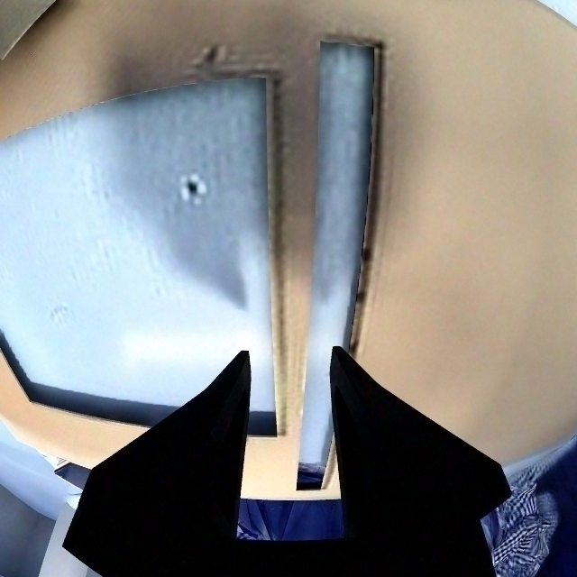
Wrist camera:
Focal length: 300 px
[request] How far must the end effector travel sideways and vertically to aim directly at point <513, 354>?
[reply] Needs 127 mm right and 19 mm down to point at point <513, 354>.
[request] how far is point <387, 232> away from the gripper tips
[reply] Distance is 61 mm.
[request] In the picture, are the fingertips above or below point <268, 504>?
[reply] The fingertips appear above point <268, 504> in the picture.
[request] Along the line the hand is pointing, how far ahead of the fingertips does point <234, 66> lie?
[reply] Roughly 19 mm ahead of the tips.
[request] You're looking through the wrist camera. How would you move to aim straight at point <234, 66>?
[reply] That's 18 mm left and 104 mm up.
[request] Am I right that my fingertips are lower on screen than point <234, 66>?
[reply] Yes.
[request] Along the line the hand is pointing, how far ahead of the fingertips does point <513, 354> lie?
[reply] 14 mm ahead.
